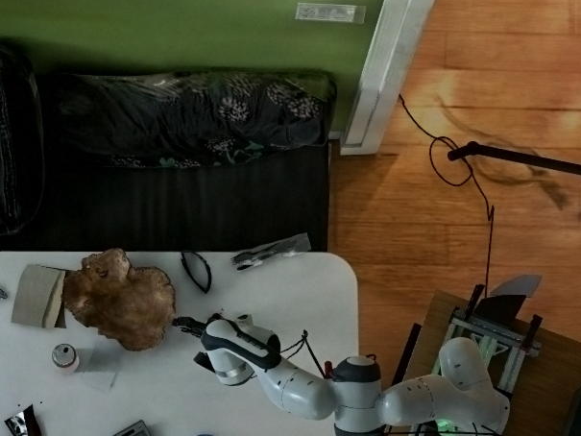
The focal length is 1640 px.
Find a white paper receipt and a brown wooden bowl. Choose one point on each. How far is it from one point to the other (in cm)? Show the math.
White paper receipt: at (106, 370), depth ≈ 448.2 cm
Brown wooden bowl: at (145, 305), depth ≈ 452.5 cm
Difference across the image ≈ 19.9 cm
Depth difference = 452.5 - 448.2 = 4.3 cm
Straight-line distance = sqrt(difference across the image^2 + depth difference^2) = sqrt(19.9^2 + 4.3^2) = 20.4 cm
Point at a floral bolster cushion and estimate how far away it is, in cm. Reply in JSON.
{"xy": [80, 133], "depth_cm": 472.6}
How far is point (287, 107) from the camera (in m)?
4.738
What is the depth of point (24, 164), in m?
4.578
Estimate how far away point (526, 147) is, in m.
5.522
